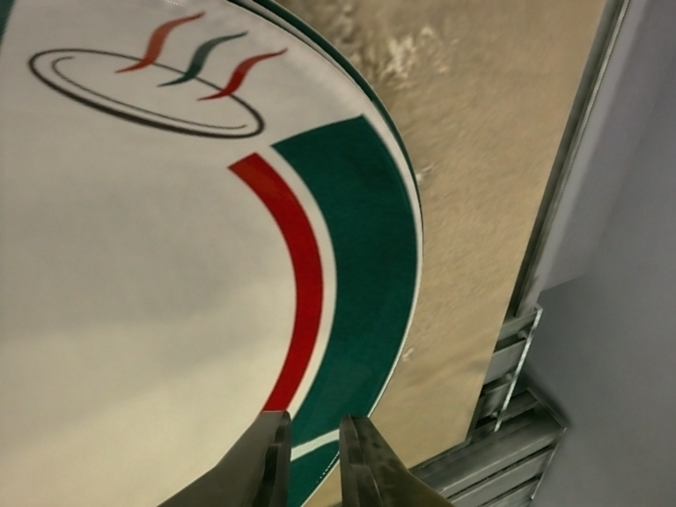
**So how far is the spot at pixel (465, 37) from the spot at pixel (112, 408) in inches? Number only.**
5

**From this vantage point, how far off is the spot at pixel (159, 62) in inches? Number only.**
4

**Can you estimate how far the spot at pixel (443, 445) is from the spot at pixel (159, 62) in inches? Number only.**
10

**is the camera less than 10 inches away from the spot at pixel (465, 37)
Return a boolean.**
true

**what depth is the spot at pixel (428, 297) at
Give it in inches. Number only.**
10

**Check which of the spot at pixel (443, 445) and the spot at pixel (617, 6) is farther from the camera.**
spot at pixel (443, 445)

**What depth would a depth sensor at the camera report for the spot at pixel (112, 408) in inches? Number only.**
7

**need distance the spot at pixel (664, 219) to the spot at pixel (617, 6)
Give it in inches. Number only.**
4

